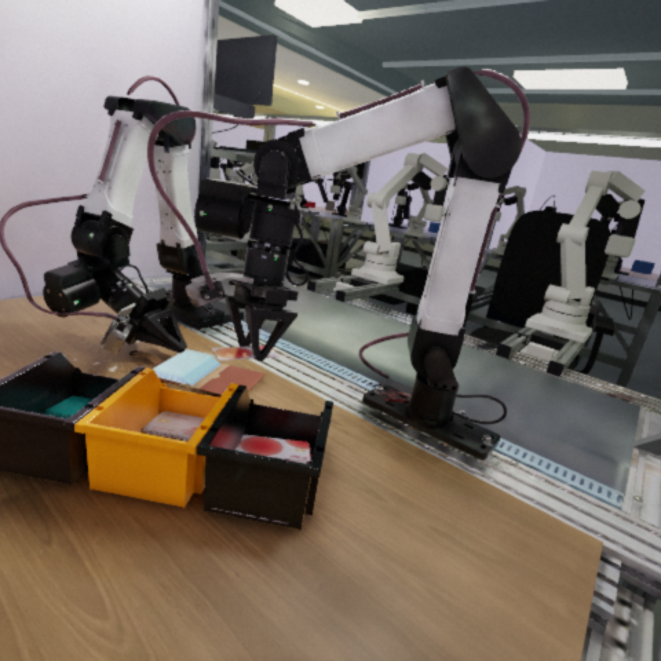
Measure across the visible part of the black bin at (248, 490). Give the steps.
Actual size ≈ 12.0 cm
Opposite edges: (199, 443), (322, 466)
Apparent size = √((322 − 199)² + (466 − 443)²) = 125 px
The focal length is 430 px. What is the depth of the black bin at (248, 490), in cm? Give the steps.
Distance = focal length × actual size ÷ apparent size = 430 × 12.0 ÷ 125 = 41.3 cm
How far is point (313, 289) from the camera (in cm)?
136.4
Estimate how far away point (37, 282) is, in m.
1.013
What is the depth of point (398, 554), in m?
0.426
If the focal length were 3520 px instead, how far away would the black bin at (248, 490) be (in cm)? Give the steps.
Distance = focal length × actual size ÷ apparent size = 3520 × 12.0 ÷ 125 = 337.9 cm
